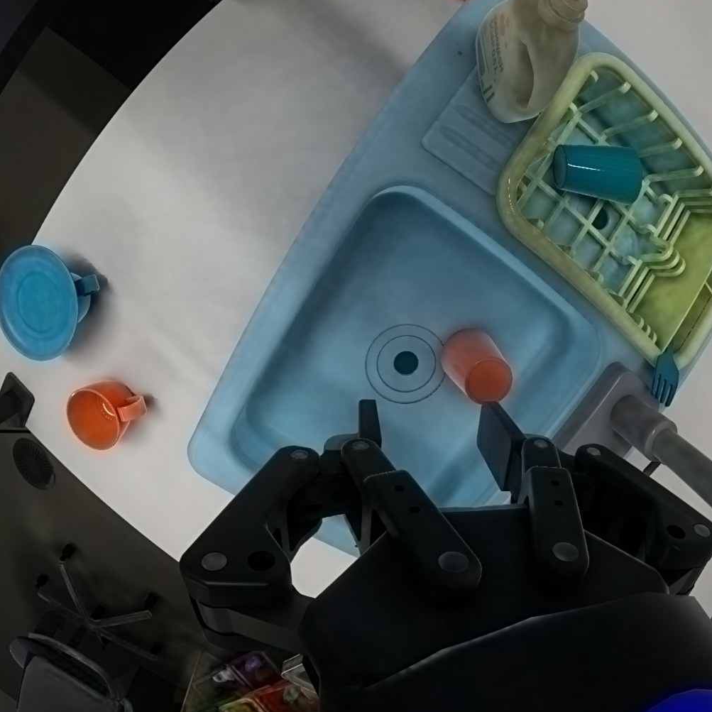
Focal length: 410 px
Query: From the wrist cam's point of view, where is the red cup at pixel <469, 354> relative to the gripper's aim, horizontally and vertically? Use millimeters. Positive means left and down.
Result: (-39, -5)
Query: Robot self-check: advance 100 mm in gripper direction; still short of the red cup at pixel <469, 354>? True or false?
Result: False
Query: What 3D move, in the hand's own frame, puts the fingertips on the yellow green dish basket at pixel <691, 277>? Use millimeters. Positive means left and down and forward.
Result: (-199, -72, 64)
Query: I need to know which of the teal tumbler and the grey toy faucet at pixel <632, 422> is closer to the gripper fingertips.
Result: grey toy faucet
Query: Fingers closer to the spot at <460, 228> or the blue toy fork?
Result: spot at <460, 228>
Query: What is the lateral distance, with direction, from the gripper tips to the spot at <366, 223>? Use millimeters. Use signs: + is left.
Result: 23
